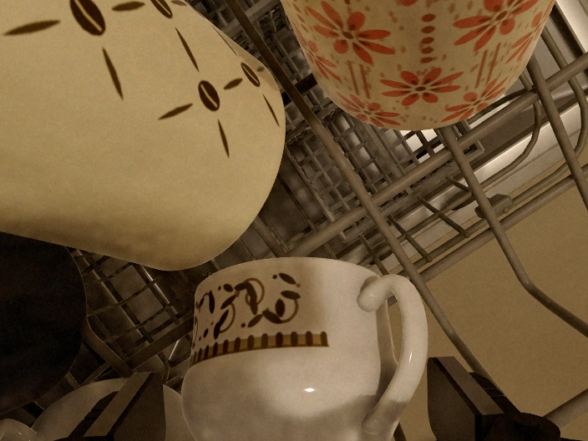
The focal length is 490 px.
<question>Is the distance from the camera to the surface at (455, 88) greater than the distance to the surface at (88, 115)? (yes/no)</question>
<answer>Yes</answer>
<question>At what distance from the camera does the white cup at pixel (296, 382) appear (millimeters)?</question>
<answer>The camera is 120 millimeters from the white cup at pixel (296, 382).</answer>
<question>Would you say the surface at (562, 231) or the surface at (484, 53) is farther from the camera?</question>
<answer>The surface at (562, 231) is the more distant one.</answer>
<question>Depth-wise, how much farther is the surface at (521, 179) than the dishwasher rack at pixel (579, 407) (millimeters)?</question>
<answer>Roughly 398 millimeters farther from the camera.</answer>
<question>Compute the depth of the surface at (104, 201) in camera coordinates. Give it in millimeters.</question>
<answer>It's about 114 millimeters away.</answer>
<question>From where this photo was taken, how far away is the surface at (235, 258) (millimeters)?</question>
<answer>I'd estimate 550 millimeters.</answer>
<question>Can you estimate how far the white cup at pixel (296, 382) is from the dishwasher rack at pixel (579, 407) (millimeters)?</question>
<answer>It comes to 79 millimeters.</answer>
